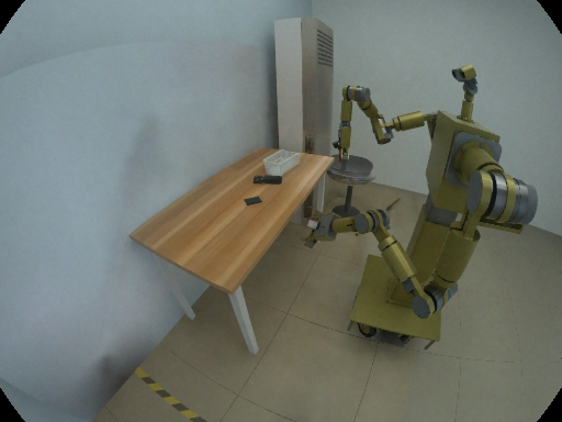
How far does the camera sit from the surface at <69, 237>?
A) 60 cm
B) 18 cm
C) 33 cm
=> A)
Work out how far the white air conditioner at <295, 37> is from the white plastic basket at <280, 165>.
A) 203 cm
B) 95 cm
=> B)
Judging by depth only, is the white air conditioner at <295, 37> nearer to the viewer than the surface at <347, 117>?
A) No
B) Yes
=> A)
